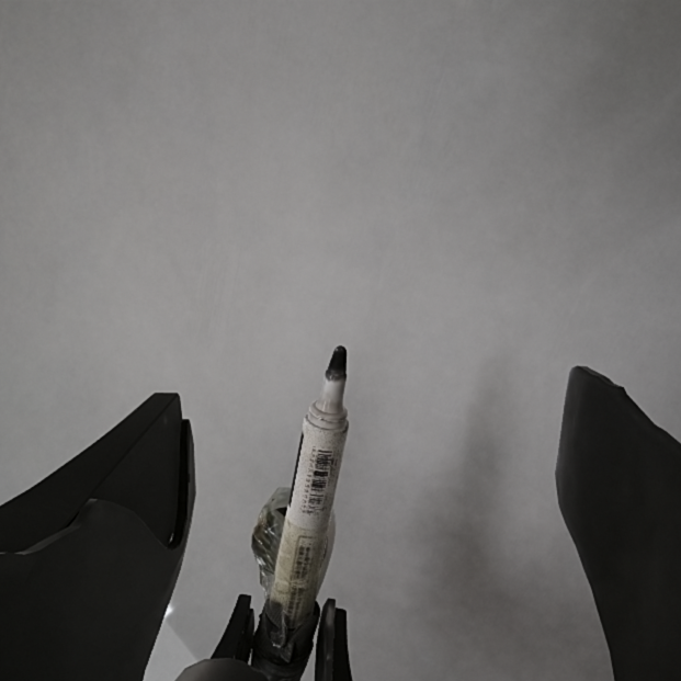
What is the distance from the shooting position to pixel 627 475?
0.099 meters

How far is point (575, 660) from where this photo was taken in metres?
0.350

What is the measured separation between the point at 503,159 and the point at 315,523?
137 mm

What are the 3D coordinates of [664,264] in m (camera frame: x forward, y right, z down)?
(0.242, 0.111, -0.026)

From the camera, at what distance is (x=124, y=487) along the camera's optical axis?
100 millimetres

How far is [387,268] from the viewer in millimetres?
268

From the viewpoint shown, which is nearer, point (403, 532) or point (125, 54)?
point (125, 54)

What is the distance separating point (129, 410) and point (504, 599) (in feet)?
0.666

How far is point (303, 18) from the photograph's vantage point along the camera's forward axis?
0.231 m

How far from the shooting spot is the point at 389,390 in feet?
0.972

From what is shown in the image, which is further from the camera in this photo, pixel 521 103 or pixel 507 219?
pixel 507 219

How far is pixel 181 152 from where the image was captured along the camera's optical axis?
26.5 centimetres

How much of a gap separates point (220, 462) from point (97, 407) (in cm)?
6.6

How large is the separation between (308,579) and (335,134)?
6.06 inches

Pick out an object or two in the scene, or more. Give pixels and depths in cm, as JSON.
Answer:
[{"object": "whiteboard marker", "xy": [288, 559], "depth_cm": 23.6}]

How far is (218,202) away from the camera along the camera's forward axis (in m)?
0.272

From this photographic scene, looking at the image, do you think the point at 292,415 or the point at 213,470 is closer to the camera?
the point at 292,415

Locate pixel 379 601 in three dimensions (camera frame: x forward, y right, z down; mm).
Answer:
(363, 20, 135)
